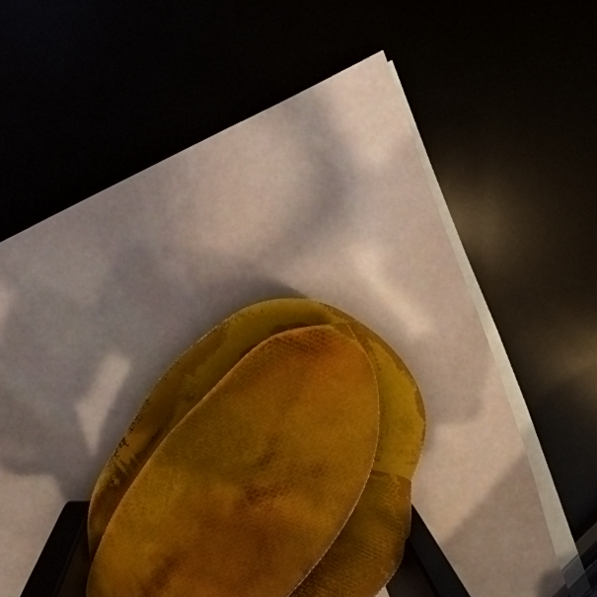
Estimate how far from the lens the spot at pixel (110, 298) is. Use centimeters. Maybe 6.8 cm.
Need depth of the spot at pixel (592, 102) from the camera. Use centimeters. Its depth is about 8.7 cm.
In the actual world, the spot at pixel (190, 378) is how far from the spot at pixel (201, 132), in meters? 0.053 m
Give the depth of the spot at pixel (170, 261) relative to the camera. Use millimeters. Roughly 69 mm.
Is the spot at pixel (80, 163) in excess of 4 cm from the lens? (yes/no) yes
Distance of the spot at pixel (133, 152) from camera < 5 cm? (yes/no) no
